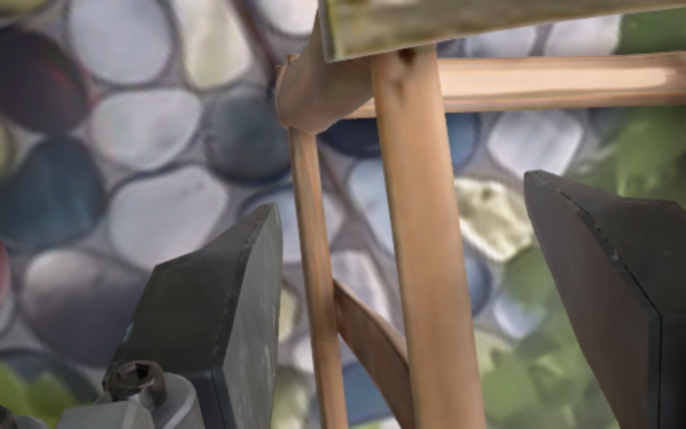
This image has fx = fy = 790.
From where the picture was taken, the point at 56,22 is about 307 millimeters away.
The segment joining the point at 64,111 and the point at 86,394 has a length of 118 millimeters.
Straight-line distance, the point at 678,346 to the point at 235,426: 46 millimeters.
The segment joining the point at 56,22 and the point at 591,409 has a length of 298 millimeters.
